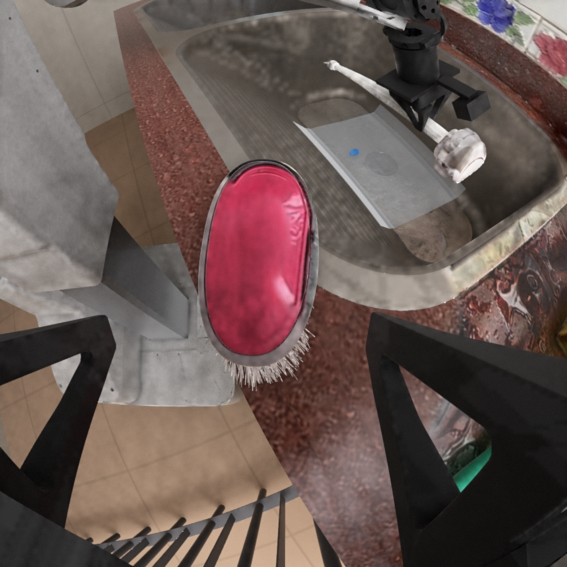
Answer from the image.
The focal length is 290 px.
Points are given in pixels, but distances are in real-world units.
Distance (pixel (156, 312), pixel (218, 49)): 53.5 centimeters
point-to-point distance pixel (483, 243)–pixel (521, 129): 30.0 centimeters
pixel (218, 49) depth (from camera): 40.1 centimeters
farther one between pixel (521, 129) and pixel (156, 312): pixel (156, 312)
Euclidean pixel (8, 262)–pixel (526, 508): 44.5 centimeters
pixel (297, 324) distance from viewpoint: 14.7 centimeters
